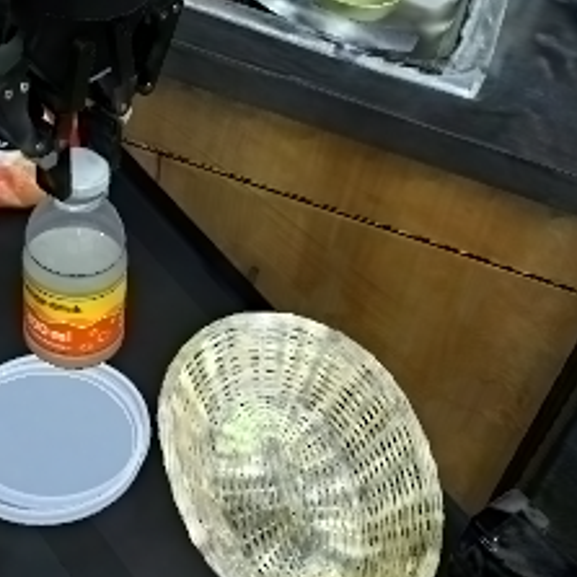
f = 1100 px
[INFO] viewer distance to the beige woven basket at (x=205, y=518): 25.2 in
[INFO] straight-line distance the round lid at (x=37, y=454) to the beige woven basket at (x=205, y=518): 4.7 in
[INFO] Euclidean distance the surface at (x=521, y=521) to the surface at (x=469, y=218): 17.7 in
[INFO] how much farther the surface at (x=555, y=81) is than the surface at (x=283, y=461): 13.0 in
